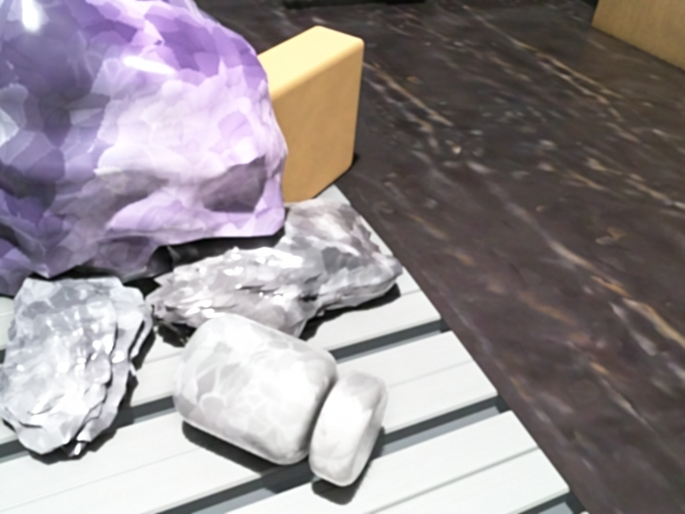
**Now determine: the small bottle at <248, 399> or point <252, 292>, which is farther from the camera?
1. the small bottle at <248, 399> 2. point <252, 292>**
2. point <252, 292>

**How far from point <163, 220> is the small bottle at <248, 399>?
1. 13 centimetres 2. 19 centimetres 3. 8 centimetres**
3. 8 centimetres

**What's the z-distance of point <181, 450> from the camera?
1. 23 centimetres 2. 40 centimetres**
1. 23 centimetres

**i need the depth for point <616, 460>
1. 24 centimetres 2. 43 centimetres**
1. 24 centimetres

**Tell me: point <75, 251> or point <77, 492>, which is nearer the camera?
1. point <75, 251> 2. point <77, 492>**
2. point <77, 492>

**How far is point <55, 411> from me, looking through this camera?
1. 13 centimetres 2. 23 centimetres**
2. 23 centimetres

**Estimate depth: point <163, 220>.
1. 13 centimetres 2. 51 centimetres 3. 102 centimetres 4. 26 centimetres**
4. 26 centimetres

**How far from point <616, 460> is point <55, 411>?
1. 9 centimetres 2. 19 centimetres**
2. 19 centimetres

